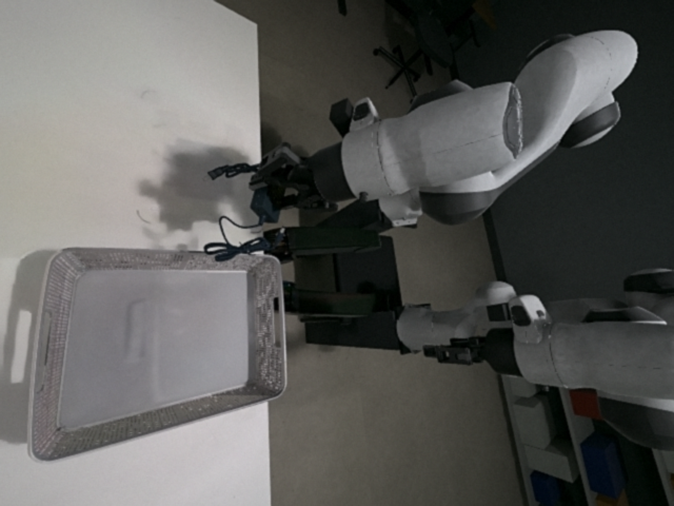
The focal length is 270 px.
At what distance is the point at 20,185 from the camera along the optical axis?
47.5cm

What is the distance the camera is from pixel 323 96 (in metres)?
2.083

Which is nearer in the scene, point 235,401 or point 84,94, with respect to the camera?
point 235,401

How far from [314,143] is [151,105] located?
1.381m

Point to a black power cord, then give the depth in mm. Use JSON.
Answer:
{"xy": [272, 194], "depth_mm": 415}

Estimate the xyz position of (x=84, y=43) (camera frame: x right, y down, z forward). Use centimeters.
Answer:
(-54.8, -45.4, 58.2)

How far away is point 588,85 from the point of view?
14.90 inches

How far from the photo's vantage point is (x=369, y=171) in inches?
11.82

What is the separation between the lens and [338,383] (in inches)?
62.33

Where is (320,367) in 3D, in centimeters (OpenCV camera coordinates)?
(-9.4, 65.8, 154.1)

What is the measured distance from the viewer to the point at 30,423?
0.337 meters

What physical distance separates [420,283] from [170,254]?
2026 mm

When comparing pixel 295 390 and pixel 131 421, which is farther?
pixel 295 390

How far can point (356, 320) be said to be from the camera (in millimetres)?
1167

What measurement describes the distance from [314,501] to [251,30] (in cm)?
203.2

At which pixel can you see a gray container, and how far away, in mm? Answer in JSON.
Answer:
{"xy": [167, 358], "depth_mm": 534}

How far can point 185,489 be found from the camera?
0.507m

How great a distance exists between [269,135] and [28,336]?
5.084 ft

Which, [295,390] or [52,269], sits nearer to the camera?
[52,269]
